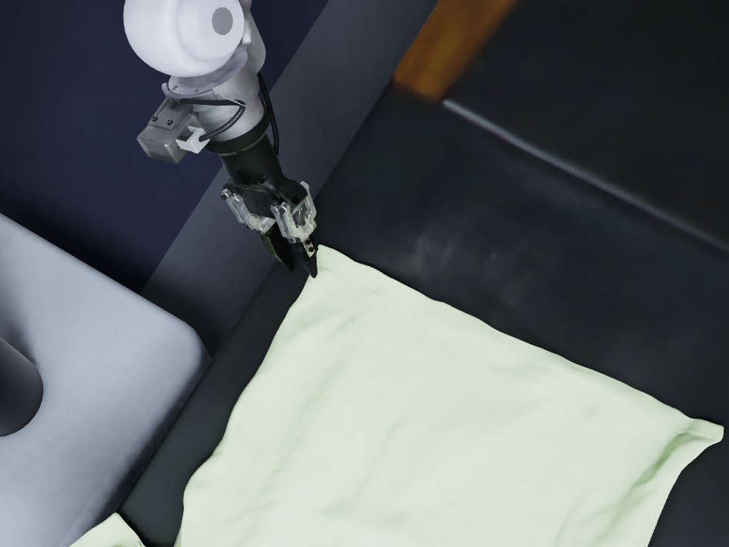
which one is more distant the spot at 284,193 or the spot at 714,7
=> the spot at 714,7
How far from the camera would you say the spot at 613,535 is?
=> about 95.2 cm
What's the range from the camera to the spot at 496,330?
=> about 103.7 cm
